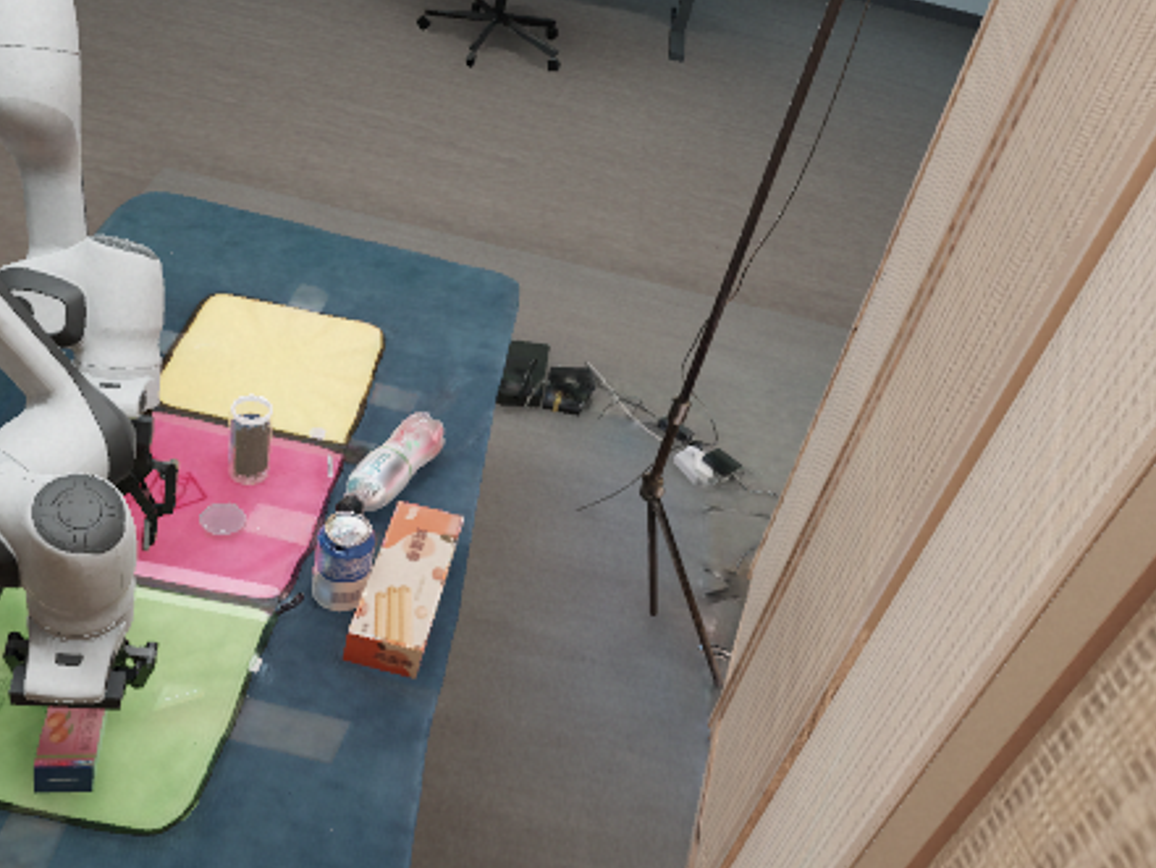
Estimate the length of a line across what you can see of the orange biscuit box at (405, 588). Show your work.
True size ≈ 8.5 cm
Endpoints: (369, 577), (439, 599)
Apparent size = √((439 - 369)² + (599 - 577)²) = 73 px
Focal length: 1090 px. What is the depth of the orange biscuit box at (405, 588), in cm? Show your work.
Depth = focal length × true size / apparent size = 1090 × 8.5 / 73 = 126.9 cm
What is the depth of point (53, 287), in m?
1.121
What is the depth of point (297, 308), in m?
1.720
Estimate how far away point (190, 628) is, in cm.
122.1
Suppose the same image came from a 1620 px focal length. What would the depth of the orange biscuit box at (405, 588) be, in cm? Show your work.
Depth = focal length × true size / apparent size = 1620 × 8.5 / 73 = 188.6 cm
